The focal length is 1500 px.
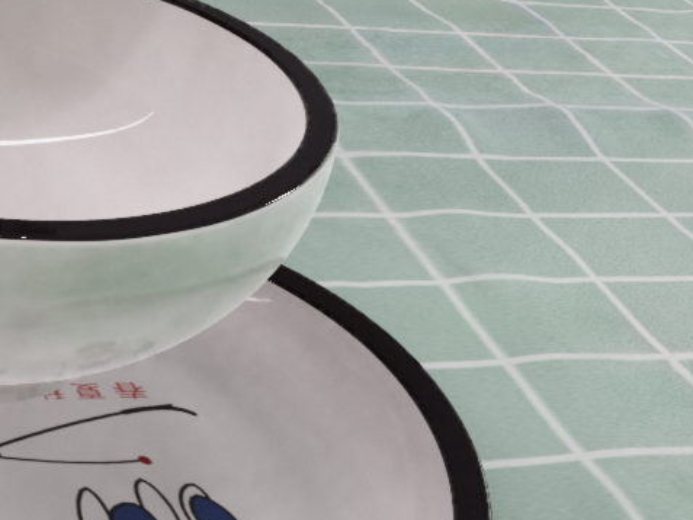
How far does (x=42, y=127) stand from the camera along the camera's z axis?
0.947 feet

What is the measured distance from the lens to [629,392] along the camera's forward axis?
36.8 centimetres

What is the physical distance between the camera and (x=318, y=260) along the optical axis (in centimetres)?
39.8

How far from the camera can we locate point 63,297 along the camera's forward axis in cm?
20.0

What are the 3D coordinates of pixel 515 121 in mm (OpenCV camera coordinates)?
(57, -47, 512)

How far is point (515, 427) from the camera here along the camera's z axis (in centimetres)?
34.4

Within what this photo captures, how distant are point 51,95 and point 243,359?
0.248 feet

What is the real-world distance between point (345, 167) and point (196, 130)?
178 millimetres

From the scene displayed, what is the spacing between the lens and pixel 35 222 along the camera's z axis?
197 mm

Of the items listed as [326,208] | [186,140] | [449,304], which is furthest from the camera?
[326,208]

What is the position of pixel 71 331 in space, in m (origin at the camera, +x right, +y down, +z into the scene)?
(-0.038, 0.010, 0.205)

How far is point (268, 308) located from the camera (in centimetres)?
33.5

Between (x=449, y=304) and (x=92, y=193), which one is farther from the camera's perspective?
(x=449, y=304)

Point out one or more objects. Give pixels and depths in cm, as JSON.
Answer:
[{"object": "white bowl", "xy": [22, 151], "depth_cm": 28.7}]

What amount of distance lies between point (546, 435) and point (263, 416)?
0.070 meters

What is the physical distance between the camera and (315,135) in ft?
0.781

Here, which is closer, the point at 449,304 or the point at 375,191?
the point at 449,304

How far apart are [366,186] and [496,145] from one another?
63mm
